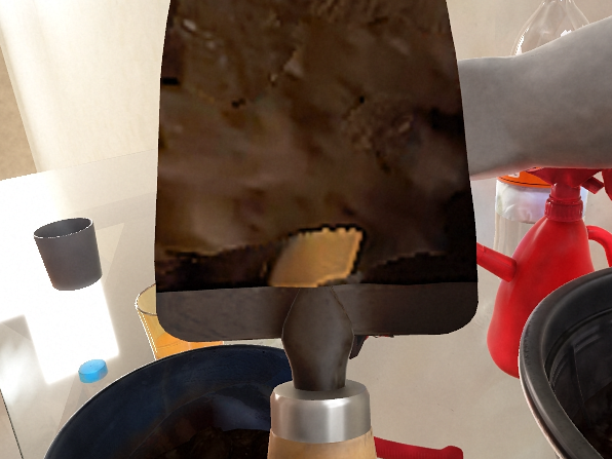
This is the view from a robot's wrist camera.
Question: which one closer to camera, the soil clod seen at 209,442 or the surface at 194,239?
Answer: The surface at 194,239

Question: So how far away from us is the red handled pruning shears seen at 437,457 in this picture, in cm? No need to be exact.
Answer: 41 centimeters

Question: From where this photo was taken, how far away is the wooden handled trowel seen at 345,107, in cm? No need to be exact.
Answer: 10 centimeters

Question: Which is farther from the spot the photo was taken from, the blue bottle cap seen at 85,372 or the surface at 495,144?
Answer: The blue bottle cap seen at 85,372

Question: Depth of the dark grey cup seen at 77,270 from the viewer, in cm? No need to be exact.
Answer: 78 centimeters

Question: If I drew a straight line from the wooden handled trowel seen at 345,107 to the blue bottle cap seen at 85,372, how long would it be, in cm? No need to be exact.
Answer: 56 centimeters

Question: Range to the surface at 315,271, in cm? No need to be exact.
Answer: 10 centimeters

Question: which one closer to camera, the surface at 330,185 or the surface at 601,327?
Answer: The surface at 330,185

